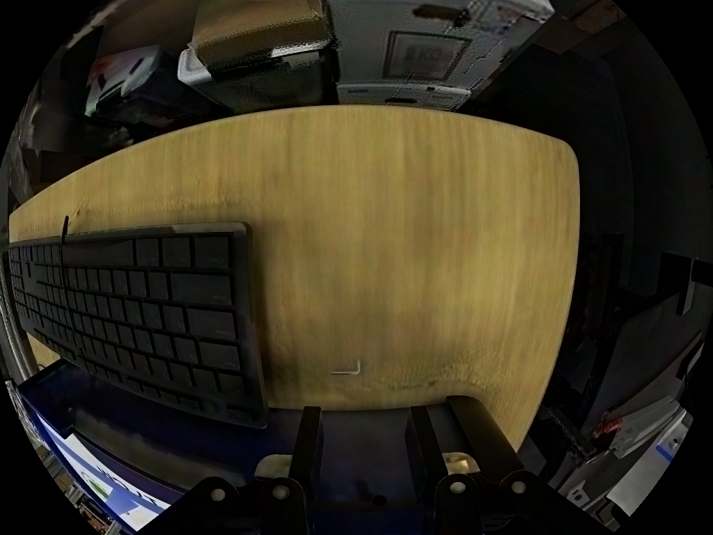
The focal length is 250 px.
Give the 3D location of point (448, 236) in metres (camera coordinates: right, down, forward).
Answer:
(0.054, -0.018, 0.142)

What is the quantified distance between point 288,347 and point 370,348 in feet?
0.17

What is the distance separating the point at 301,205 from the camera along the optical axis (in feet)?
0.45

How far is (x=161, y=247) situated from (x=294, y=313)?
8.9cm

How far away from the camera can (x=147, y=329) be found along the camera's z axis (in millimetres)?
119

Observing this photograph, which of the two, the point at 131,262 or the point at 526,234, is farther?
the point at 526,234

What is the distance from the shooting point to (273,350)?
0.503ft

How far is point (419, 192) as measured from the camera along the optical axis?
0.14m

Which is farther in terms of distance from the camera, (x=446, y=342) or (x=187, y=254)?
(x=446, y=342)

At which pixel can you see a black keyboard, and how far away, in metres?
(155, 331), 0.119 metres

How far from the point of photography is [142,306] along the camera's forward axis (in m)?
0.12

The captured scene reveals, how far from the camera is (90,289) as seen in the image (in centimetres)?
11.3

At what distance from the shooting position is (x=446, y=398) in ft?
0.53

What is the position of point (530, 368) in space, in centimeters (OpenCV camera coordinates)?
(14.1, 8.2, 16.3)

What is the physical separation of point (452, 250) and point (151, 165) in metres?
0.21

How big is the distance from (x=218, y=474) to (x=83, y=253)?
17.6cm

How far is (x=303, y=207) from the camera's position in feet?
0.45
